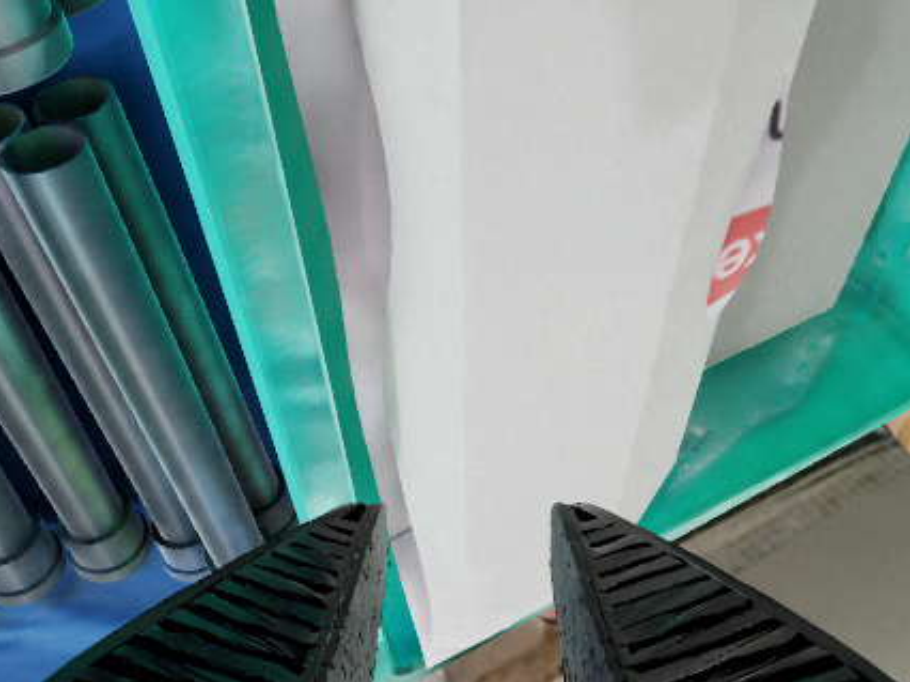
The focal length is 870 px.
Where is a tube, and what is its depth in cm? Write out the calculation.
Position in the image: (144, 375)
Opposite edges: (104, 359), (168, 324)
Apparent size = sqrt((168 - 104)^2 + (359 - 324)^2) = 73 px
True size: about 2.3 cm
Distance from the camera = focal length * true size / apparent size = 870 * 2.3 / 73 = 27.4 cm
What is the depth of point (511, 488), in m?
0.23
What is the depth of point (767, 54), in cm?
17.6
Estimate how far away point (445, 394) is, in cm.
19.2
